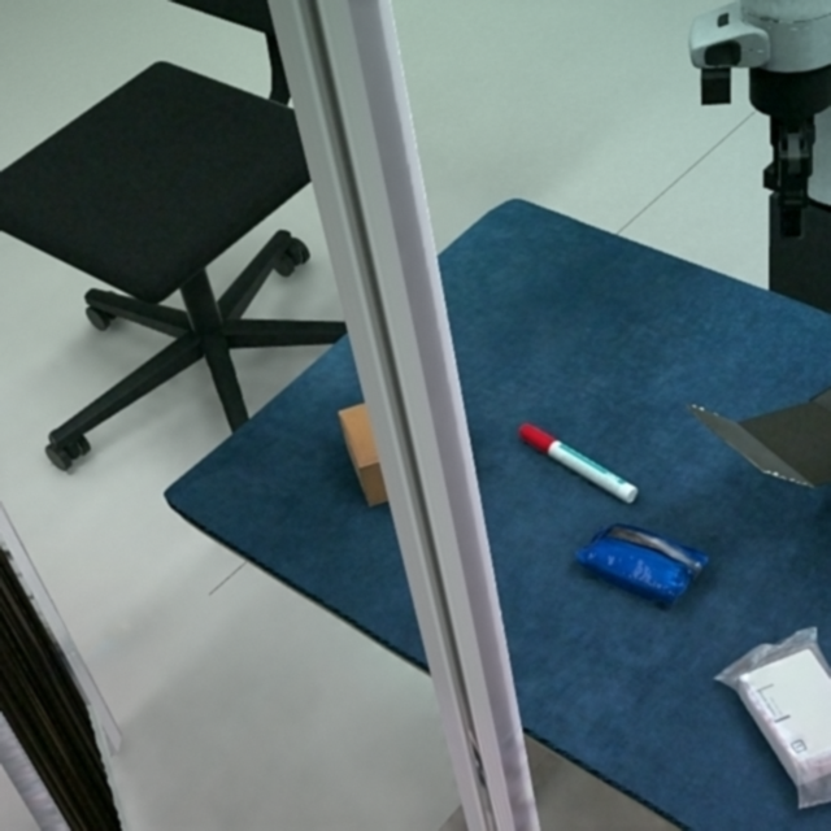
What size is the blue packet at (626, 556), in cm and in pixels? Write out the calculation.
True size: about 10.3 cm
Edges: (590, 542), (688, 581)
Size in the image = sqrt((688 - 590)^2 + (581 - 542)^2) = 105 px
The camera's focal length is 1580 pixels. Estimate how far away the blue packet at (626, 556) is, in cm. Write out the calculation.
Depth = focal length * true size / size in the image = 1580 * 10.3 / 105 = 155.0 cm
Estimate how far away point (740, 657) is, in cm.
142.0
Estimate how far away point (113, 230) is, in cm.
241.8
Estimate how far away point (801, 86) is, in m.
1.34
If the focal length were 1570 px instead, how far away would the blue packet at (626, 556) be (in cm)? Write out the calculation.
Depth = focal length * true size / size in the image = 1570 * 10.3 / 105 = 154.0 cm
